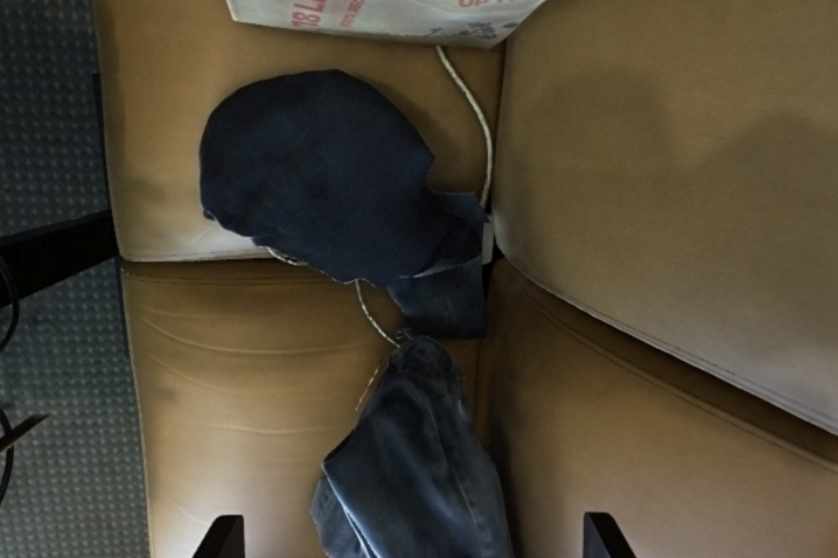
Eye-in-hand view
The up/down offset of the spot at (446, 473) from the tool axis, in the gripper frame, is 20.3 cm down.
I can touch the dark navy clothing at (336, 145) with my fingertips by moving 8.6 cm left, 14.4 cm up and 35.0 cm forward.
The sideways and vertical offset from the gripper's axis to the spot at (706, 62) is 19.1 cm right and 17.8 cm up.
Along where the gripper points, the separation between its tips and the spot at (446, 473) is 31.3 cm.
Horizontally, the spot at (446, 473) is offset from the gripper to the right.
